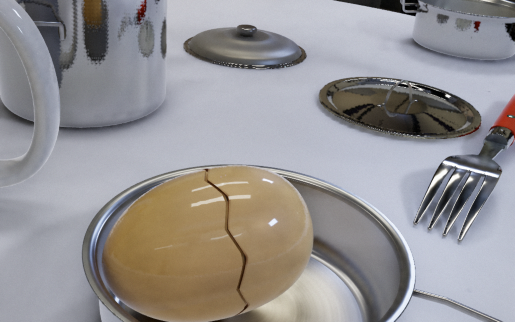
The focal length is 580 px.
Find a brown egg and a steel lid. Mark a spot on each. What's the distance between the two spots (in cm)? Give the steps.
Brown egg: pixel (161, 236), depth: about 15.5 cm
Steel lid: pixel (225, 41), depth: about 43.1 cm
Difference across the image: about 10.8 cm
Depth difference = 43.1 - 15.5 = 27.6 cm
Total distance = sqrt(difference across the image^2 + depth difference^2) = sqrt(10.8^2 + 27.6^2) = 29.6 cm
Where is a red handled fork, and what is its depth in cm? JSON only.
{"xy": [493, 147], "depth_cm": 30.2}
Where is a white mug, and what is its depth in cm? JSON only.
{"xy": [9, 19], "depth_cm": 19.2}
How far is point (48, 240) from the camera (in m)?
0.21
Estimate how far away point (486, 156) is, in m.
0.29
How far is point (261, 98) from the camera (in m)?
0.36
